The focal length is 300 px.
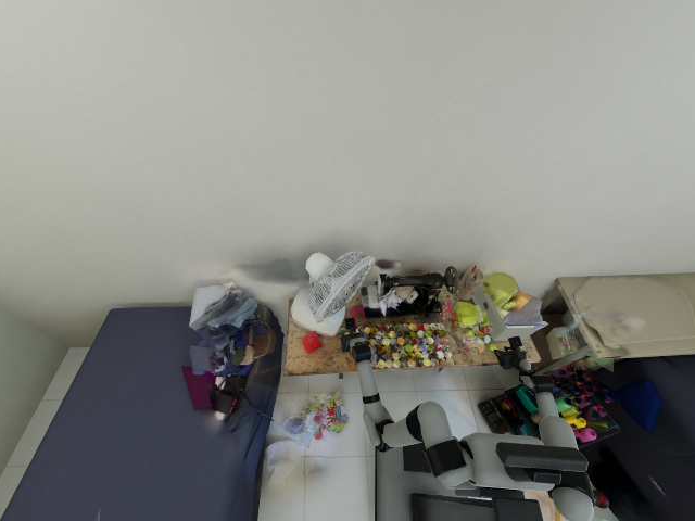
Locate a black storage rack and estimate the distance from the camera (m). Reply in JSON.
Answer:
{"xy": [516, 407], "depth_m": 1.609}

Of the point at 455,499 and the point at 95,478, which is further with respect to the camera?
the point at 95,478

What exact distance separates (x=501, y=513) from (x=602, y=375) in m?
1.37

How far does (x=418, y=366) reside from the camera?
1.35 m

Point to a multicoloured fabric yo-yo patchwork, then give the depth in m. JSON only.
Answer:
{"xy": [404, 363], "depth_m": 1.363}

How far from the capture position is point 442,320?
4.924ft

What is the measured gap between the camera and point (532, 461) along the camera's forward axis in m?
0.63

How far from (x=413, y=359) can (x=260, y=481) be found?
1176 millimetres

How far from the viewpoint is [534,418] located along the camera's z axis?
61.12 inches

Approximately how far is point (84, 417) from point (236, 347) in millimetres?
711

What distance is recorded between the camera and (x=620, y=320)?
1416mm

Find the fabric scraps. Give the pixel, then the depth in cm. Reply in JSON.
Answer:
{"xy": [295, 426], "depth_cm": 188.5}

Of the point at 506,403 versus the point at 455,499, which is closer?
the point at 455,499

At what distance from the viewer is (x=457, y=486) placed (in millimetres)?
905

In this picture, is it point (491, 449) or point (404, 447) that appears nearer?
point (491, 449)

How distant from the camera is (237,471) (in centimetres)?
124.6

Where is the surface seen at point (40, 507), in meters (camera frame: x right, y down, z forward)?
(-1.184, 0.958, 1.126)

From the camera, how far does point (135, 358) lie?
1476mm

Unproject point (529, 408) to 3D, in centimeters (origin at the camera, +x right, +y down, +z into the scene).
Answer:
(96.5, 79.5, 158.2)

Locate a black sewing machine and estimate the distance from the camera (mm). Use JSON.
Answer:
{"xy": [421, 283], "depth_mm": 1370}

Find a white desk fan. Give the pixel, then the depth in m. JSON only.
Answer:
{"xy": [307, 314], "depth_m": 1.456}

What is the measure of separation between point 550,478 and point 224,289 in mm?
1367
